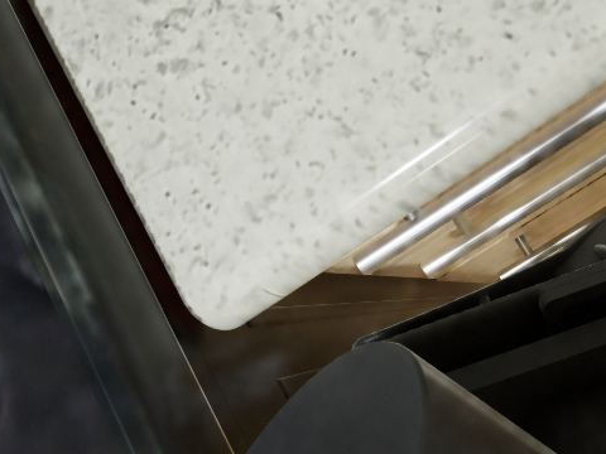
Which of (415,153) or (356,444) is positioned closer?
(356,444)

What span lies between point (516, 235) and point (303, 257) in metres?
0.475

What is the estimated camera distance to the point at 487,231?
0.482 meters

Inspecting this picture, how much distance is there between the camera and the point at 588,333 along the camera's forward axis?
0.585ft

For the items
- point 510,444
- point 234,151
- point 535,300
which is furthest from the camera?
point 234,151

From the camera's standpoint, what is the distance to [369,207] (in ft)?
1.042

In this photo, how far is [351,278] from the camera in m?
0.583

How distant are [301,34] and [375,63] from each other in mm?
36

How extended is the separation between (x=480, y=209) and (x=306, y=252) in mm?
270

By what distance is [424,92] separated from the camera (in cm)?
30.8

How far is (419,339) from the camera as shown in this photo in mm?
200

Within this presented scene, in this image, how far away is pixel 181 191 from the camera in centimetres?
35.0

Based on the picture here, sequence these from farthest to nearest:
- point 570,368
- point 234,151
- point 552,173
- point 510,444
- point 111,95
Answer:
1. point 552,173
2. point 111,95
3. point 234,151
4. point 570,368
5. point 510,444

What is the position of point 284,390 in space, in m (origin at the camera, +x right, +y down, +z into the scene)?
(-0.009, 0.080, 0.388)

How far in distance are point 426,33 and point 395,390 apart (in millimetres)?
243

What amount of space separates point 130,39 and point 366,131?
12.5 cm

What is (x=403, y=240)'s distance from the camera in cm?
37.9

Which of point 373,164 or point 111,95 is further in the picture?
point 111,95

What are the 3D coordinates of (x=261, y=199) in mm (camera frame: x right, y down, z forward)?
(-17, -11, 334)

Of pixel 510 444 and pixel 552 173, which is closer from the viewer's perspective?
pixel 510 444

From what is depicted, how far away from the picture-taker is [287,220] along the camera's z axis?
328 mm

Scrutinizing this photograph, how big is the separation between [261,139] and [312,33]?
0.049 meters

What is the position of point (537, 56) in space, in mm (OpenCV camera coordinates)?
(87, -64, 292)
